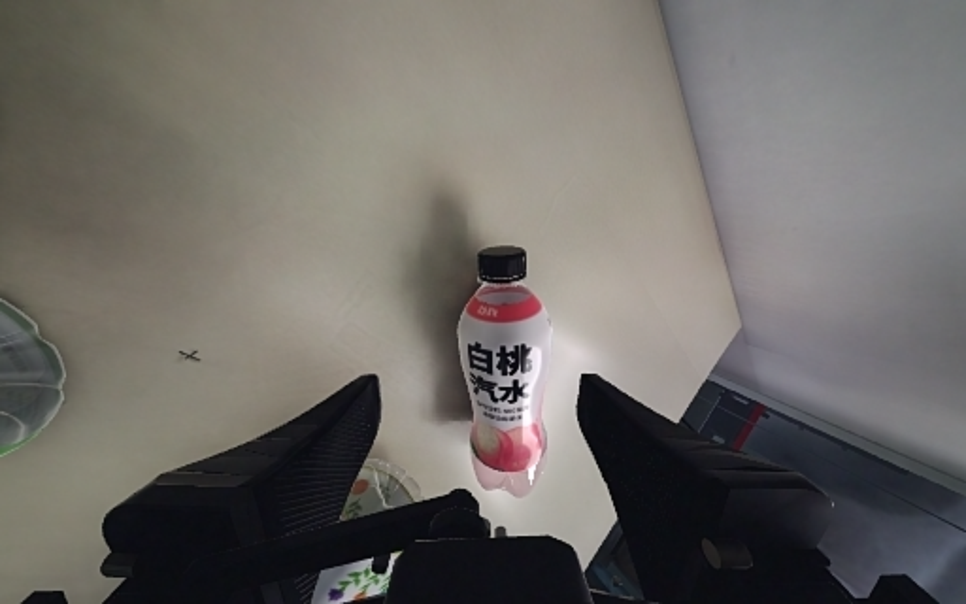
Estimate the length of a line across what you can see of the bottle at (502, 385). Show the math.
Real size ≈ 5.4 cm
Endpoints: (467, 385), (545, 385)
Size in pixels = 545 − 467 = 78 px
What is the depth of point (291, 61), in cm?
13.3
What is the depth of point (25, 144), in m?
0.104
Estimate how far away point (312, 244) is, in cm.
16.0
